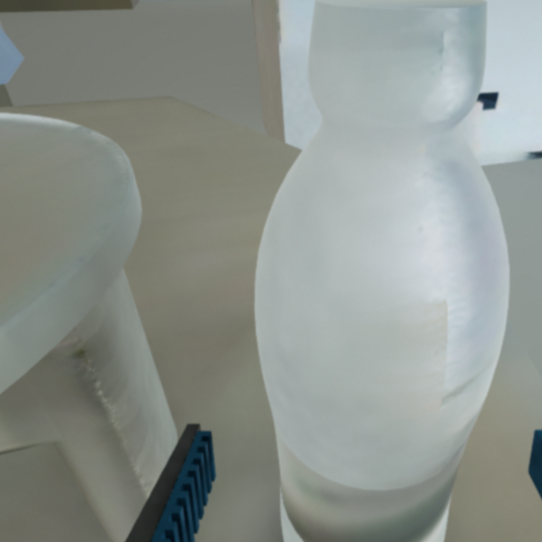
How far must the end effector move forward until its tips are level with pixel 105,422? I need it in centimetres. Number only.
1.9
Report the horizontal and vertical correction that brings the gripper in line with pixel 7,126. I need it in centimetres.
14.2 to the left, 8.7 up
Please give the horizontal and the vertical move that line up the jaws with pixel 118,375. I need it in centimetres.
8.3 to the left, 1.0 up
How far left or right should I steer the arm to line up with pixel 105,422? I need it in centimetres.
8.8 to the left
